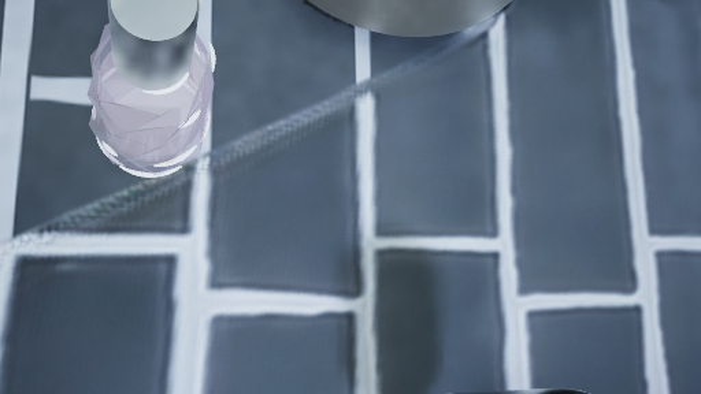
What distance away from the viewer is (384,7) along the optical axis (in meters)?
0.200

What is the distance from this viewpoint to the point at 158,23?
143mm

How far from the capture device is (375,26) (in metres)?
0.211

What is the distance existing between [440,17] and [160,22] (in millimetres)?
83

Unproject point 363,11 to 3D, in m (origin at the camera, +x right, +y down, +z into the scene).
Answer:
(0.003, -0.045, 0.205)

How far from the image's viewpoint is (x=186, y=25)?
5.68 inches

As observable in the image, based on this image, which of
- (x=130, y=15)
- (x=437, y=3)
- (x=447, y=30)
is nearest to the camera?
(x=130, y=15)

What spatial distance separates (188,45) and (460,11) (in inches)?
3.07

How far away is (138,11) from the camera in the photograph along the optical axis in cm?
14.3

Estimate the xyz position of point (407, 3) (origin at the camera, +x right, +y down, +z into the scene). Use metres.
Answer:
(0.013, -0.045, 0.196)

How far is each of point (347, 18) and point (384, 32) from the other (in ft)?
0.034

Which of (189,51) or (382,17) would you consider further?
(382,17)

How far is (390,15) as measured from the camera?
0.204m

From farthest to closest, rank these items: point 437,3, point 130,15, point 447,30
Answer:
point 447,30 → point 437,3 → point 130,15

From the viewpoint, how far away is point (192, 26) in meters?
0.145

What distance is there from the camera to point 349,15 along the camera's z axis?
0.209 m

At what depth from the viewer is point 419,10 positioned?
199 millimetres

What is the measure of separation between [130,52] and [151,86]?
0.55 inches

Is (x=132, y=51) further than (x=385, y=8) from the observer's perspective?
No

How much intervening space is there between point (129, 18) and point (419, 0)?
0.076 metres

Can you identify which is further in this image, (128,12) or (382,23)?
(382,23)

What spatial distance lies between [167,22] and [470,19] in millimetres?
93

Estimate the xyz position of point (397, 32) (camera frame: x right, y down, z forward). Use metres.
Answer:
(0.012, -0.042, 0.213)
